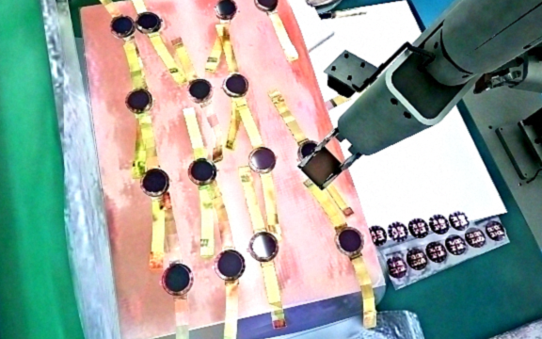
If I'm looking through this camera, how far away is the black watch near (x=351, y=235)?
around 0.470 metres
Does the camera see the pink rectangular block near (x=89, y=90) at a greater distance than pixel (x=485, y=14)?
yes
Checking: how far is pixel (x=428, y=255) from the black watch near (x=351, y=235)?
around 0.158 metres
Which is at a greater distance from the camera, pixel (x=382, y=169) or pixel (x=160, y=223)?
pixel (x=382, y=169)
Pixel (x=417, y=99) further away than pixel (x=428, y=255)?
no
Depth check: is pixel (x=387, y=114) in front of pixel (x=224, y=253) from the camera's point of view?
yes
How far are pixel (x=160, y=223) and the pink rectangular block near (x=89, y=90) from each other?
around 0.229 metres
